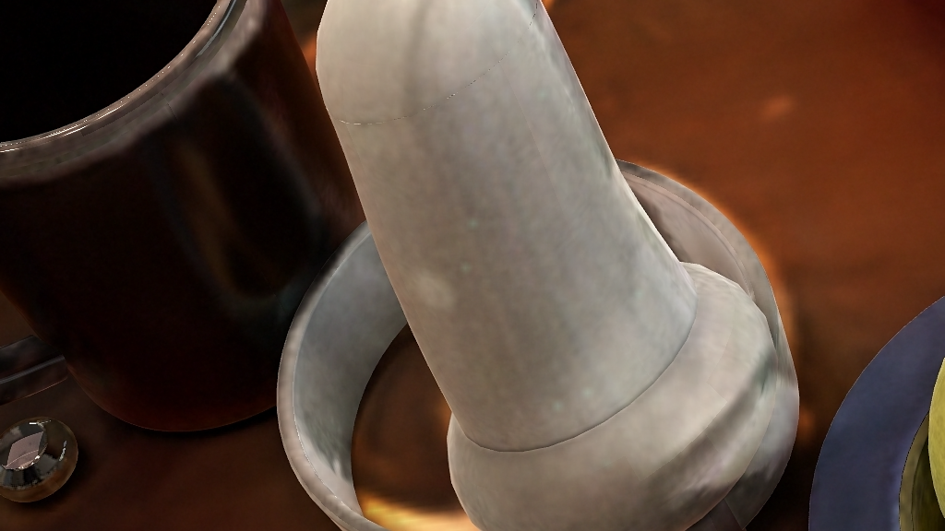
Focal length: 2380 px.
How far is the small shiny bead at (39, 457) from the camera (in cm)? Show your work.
Physical size ~ 1.7 cm
Opposite edges: (39, 416), (39, 499)
Size in the image = 499 - 416 = 83 px
Depth = focal length * physical size / size in the image = 2380 * 1.7 / 83 = 48.7 cm
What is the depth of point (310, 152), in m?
0.44
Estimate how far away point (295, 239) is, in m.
0.44
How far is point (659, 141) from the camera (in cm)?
47.5
